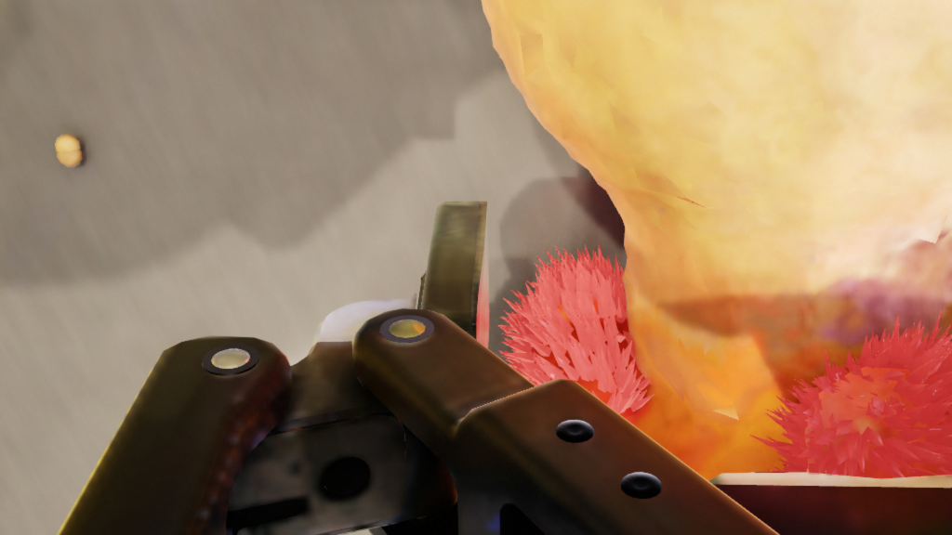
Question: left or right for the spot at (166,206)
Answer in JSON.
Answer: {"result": "left"}

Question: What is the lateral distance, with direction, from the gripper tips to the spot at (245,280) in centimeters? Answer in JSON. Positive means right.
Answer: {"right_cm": -8.5}

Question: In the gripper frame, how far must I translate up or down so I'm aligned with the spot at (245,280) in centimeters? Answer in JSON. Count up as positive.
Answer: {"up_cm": -2.6}

